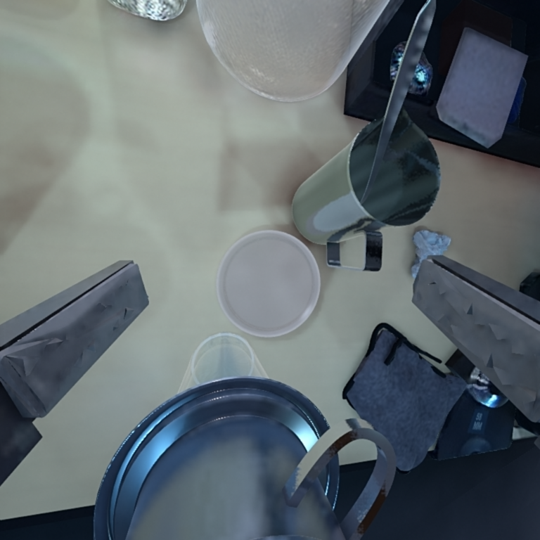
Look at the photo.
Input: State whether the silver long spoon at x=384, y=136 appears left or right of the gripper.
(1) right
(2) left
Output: (1) right
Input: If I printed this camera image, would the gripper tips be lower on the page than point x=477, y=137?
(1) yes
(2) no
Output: (1) yes
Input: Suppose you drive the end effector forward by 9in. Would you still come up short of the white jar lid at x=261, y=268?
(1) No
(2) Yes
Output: (1) No
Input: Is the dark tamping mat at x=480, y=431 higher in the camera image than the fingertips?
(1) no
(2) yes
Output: (1) no
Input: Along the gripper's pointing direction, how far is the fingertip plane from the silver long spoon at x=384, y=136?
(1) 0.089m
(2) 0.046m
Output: (1) 0.089m
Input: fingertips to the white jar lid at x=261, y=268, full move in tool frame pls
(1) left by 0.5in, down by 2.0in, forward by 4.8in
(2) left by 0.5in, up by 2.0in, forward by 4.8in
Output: (1) left by 0.5in, down by 2.0in, forward by 4.8in
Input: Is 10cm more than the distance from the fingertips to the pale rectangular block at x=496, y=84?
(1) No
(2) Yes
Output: (1) No
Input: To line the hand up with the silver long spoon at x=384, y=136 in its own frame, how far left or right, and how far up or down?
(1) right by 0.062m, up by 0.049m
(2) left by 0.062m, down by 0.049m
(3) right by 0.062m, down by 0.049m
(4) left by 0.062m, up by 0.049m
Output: (1) right by 0.062m, up by 0.049m
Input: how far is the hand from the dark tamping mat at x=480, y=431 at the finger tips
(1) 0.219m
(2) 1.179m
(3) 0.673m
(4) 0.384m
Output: (4) 0.384m
